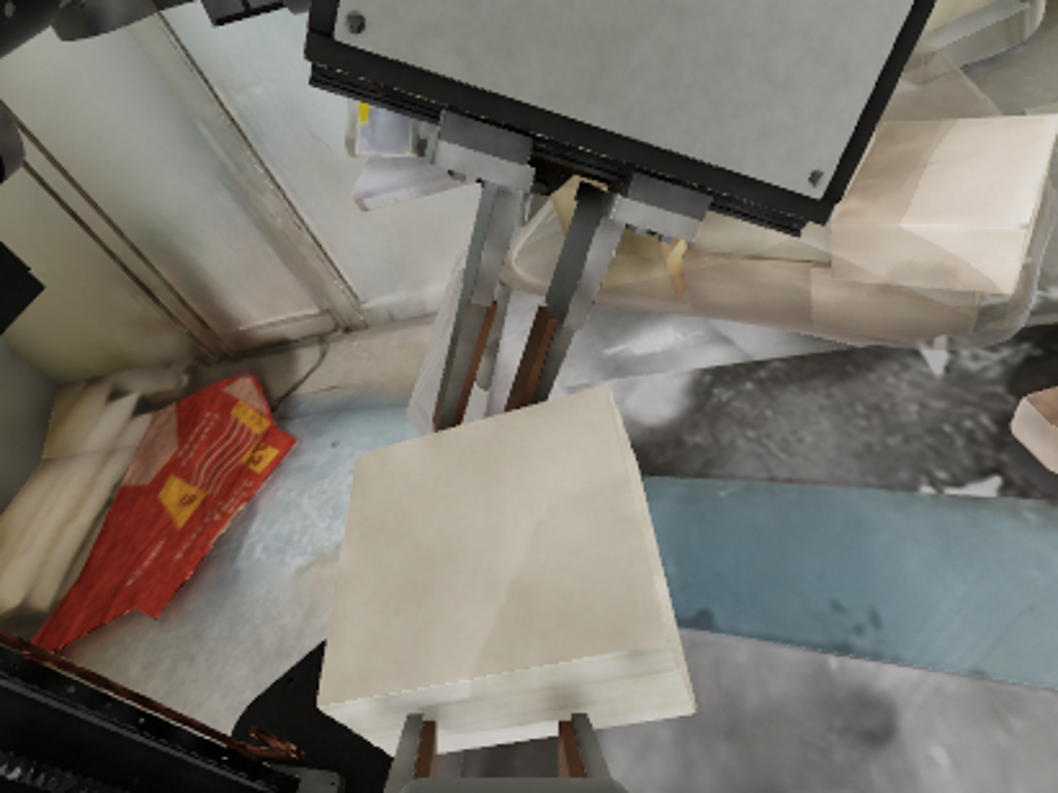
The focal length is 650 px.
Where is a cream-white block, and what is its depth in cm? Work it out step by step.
Position in the image: (994, 225)
Edges: (924, 169), (1039, 205)
Apparent size = sqrt((1039 - 924)**2 + (205 - 169)**2) = 121 px
True size ~ 5.1 cm
Depth = focal length * true size / apparent size = 650 * 5.1 / 121 = 27.4 cm
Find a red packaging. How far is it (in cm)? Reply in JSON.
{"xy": [196, 490], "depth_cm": 180.4}
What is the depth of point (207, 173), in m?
1.564
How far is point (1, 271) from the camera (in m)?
0.296
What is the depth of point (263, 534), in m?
1.608
